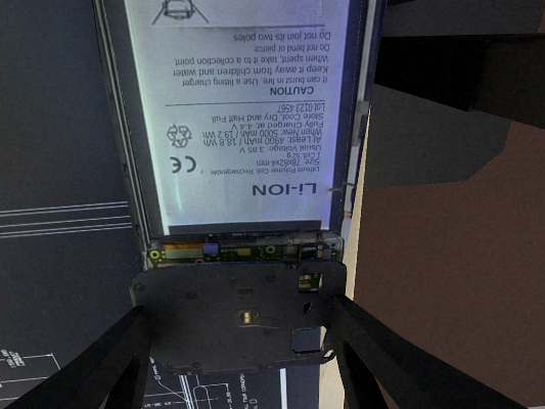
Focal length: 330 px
The real-world distance between the black cover plate at (236, 309) and the spot at pixel (303, 182) is approximately 5 cm.
The estimated depth of the black cover plate at (236, 309) from the camera is 10 cm.
For the spot at pixel (511, 199) versus the spot at pixel (97, 194), the deeper object is the spot at pixel (511, 199).
